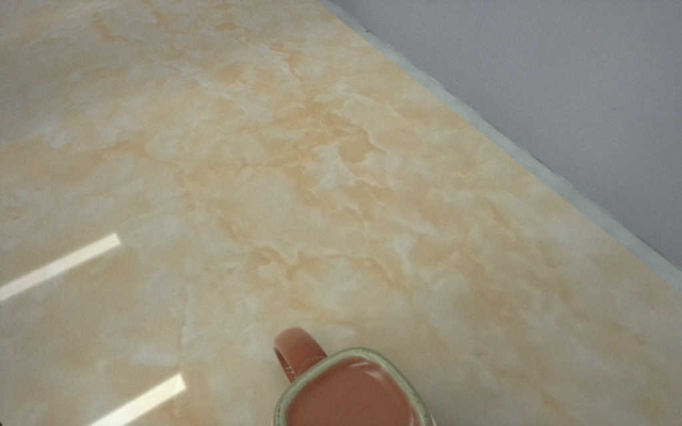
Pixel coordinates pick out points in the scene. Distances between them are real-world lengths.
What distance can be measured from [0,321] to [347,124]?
24.8 cm

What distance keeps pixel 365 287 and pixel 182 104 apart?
8.64 inches

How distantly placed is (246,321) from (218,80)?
8.79 inches

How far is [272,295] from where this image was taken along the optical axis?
286 mm

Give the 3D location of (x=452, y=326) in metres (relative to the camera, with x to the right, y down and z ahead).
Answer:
(0.059, 0.060, 0.268)

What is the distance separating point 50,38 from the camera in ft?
1.56

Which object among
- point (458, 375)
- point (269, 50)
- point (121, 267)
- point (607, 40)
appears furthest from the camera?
point (269, 50)

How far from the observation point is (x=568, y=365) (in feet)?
0.82

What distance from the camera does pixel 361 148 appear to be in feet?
1.17

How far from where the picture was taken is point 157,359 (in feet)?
0.87

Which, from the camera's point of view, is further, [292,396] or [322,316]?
[322,316]

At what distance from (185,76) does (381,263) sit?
245 millimetres

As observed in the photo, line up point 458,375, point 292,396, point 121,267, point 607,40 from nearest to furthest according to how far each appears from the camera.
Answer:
point 292,396 < point 458,375 < point 607,40 < point 121,267

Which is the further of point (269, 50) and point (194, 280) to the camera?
point (269, 50)

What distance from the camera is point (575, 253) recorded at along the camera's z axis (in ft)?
0.96

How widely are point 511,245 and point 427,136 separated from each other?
0.10m

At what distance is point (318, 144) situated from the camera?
363mm

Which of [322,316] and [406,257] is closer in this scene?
[322,316]

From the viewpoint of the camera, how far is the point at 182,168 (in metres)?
0.35

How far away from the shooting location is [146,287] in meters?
0.29

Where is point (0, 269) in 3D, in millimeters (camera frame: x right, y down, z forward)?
(-205, 34, 309)

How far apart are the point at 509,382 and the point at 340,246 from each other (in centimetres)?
11.7

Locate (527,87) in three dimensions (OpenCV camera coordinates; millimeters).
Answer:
(123, -83, 339)
